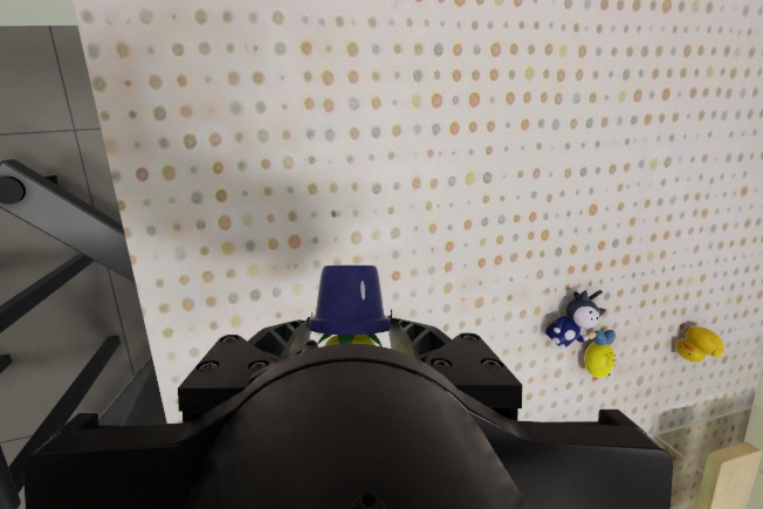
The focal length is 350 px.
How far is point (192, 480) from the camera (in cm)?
7.6
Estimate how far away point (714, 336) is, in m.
0.34
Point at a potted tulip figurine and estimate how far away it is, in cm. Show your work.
Pixel: (364, 315)
Edges: (317, 305), (382, 305)
Span in the image = 382 - 317 = 65 px
Actual span ≈ 3.1 cm
Depth = focal length · actual span / span in the image = 350 · 3.1 / 65 = 16.7 cm
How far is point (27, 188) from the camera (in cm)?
71.3
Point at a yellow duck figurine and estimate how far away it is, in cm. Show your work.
Pixel: (687, 349)
Edges: (699, 326), (699, 361)
Span in the image = 361 - 326 = 35 px
Actual span ≈ 3.4 cm
Depth = focal length · actual span / span in the image = 350 · 3.4 / 35 = 34.0 cm
